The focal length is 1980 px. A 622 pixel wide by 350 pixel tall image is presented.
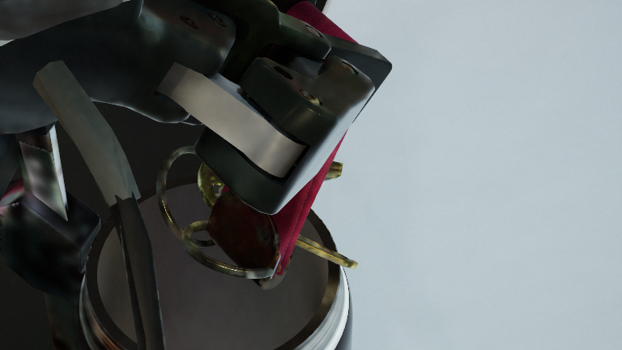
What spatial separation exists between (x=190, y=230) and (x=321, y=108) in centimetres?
14.8

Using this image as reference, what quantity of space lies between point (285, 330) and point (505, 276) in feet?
0.73

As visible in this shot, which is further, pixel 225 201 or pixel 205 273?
pixel 205 273

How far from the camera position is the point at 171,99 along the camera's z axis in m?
0.43

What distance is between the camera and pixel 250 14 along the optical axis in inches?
18.35

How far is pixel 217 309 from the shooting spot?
67.3 centimetres

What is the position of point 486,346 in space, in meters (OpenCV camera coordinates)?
(0.075, 0.073, 0.844)

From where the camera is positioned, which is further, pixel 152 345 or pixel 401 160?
pixel 401 160

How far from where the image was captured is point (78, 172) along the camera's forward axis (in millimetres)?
1859

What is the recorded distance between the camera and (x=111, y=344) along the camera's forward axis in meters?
0.59

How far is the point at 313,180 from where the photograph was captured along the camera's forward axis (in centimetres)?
55.3

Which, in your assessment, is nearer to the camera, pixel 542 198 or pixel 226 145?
pixel 226 145

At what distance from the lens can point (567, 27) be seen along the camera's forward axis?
0.97m

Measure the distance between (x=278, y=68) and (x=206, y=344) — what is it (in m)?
0.26

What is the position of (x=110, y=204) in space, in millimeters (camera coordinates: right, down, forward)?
(-37, 5, 361)

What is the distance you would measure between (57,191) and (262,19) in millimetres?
345

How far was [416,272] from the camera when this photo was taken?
87.0cm
